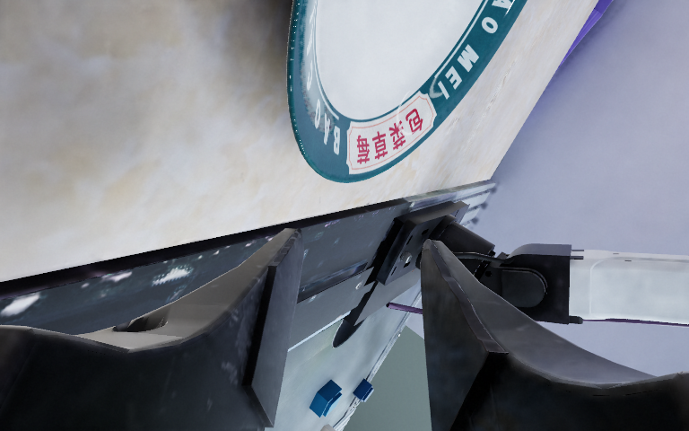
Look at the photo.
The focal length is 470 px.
Taken left-right from the claw, the point at (253, 49) is located 41 millimeters left.
To reach the point at (166, 198), the hand has to go left.
Measured left/right from the fingertips, the point at (39, 74) sits 80 millimeters left.
Moving straight along its axis, the tool tip reaches the level of the point at (39, 74) after 11 millimeters.
